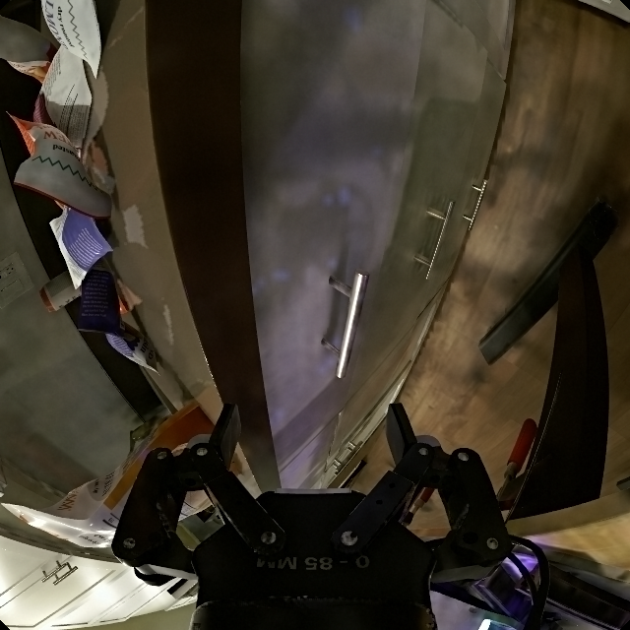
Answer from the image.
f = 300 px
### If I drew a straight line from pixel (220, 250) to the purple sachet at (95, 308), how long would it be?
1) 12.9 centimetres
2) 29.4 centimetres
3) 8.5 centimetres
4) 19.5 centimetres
4) 19.5 centimetres

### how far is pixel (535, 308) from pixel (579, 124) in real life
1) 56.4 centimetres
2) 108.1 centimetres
1) 56.4 centimetres

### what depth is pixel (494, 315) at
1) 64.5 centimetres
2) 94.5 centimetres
2) 94.5 centimetres

